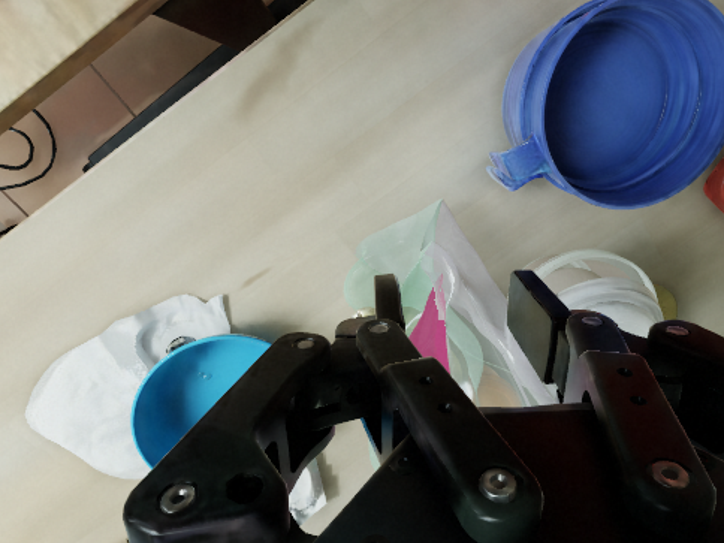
### Estimate, in the real 3D scene, the distance from the surface at (277, 111) to the blue cup near (657, 100). No need to be exact.
They're about 0.23 metres apart.

### Estimate, in the real 3D scene, the distance from the surface at (299, 275) to the surface at (494, 38). No need to be exact.
They're about 0.20 metres apart.

### Estimate, in the real 3D scene, the distance from the surface at (57, 231) to the surface at (48, 108). No need to be exact.
They're about 1.00 metres apart.

